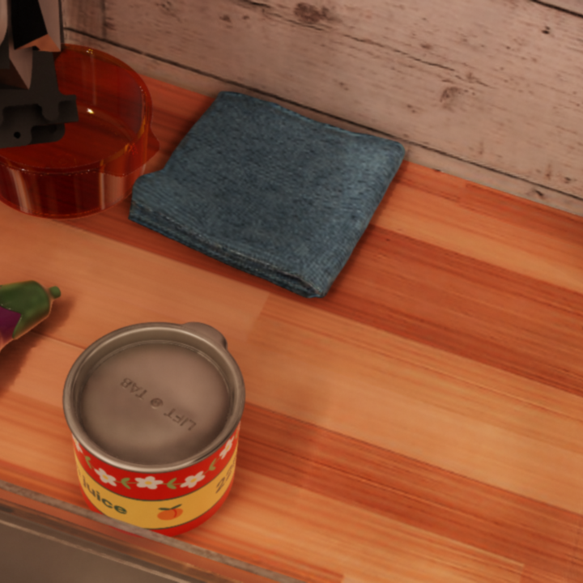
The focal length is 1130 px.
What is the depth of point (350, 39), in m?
0.540
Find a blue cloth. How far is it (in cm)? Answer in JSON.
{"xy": [240, 173], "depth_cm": 55.1}
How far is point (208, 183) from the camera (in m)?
0.543
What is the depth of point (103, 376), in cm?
42.3
